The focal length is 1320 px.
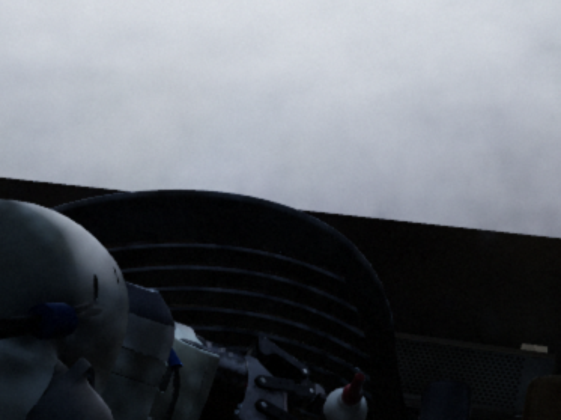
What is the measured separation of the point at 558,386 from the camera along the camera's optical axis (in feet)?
4.486

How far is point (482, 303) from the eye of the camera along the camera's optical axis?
150.7 cm

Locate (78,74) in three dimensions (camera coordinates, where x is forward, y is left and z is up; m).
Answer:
(1.692, 0.255, 0.172)

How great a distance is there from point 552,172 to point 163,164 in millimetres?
450

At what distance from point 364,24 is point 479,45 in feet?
0.505

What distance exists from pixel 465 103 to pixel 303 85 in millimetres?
203

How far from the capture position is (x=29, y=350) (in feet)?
2.087

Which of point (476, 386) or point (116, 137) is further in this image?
point (116, 137)

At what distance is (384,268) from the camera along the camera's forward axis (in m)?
1.509

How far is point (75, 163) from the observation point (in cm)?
157.7

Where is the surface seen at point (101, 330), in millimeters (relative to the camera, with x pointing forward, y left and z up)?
(713, 95, -64)

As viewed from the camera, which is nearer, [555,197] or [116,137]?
[555,197]

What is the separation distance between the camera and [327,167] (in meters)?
1.514

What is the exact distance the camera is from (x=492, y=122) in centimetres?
152.6

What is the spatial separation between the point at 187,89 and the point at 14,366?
105.5cm

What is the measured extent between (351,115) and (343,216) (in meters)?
0.162

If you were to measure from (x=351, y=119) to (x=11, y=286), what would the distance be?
95.0cm

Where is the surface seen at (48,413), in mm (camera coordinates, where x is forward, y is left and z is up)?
(589, 101, -89)

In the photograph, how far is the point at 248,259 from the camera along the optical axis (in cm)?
136.5

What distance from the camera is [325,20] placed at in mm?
1698
